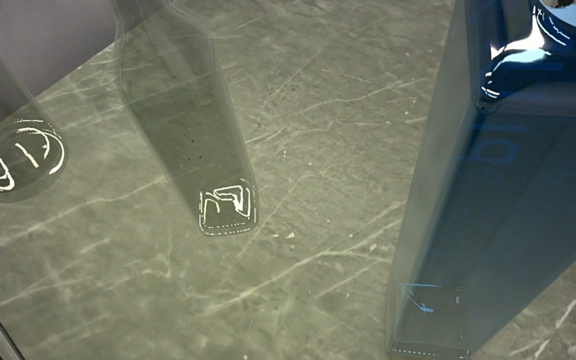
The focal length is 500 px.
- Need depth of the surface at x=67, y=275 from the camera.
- 41.5 cm
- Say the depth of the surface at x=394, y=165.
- 44.0 cm
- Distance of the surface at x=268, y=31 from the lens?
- 54.1 cm
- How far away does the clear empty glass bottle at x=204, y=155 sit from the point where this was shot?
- 31.4 cm
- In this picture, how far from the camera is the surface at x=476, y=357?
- 35.4 cm
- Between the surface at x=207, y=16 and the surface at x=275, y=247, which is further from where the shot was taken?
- the surface at x=207, y=16
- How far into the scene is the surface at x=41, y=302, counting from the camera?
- 40.5 cm
